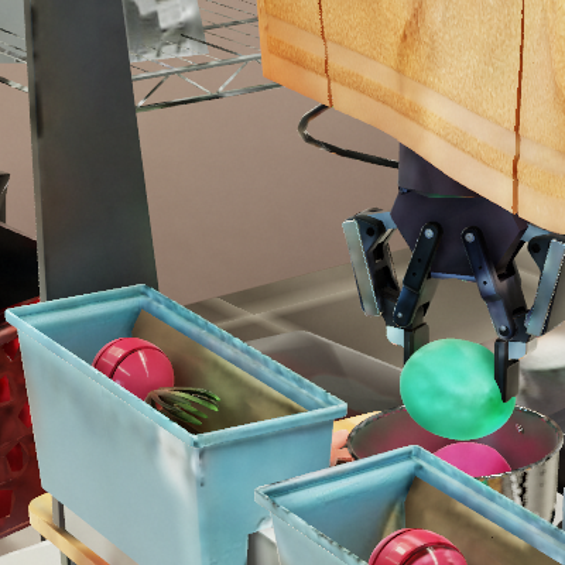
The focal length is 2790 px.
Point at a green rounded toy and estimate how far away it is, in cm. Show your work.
Position in the image: (441, 391)
Endpoints: (430, 342), (477, 437)
Span in pixels = sqrt((477 - 430)^2 + (437 - 342)^2) = 106 px
Physical span ≈ 6.1 cm
Distance = focal length * physical span / span in pixels = 2790 * 6.1 / 106 = 160.6 cm
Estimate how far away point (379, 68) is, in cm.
139.8
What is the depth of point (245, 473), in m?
1.562
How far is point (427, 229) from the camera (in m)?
1.597
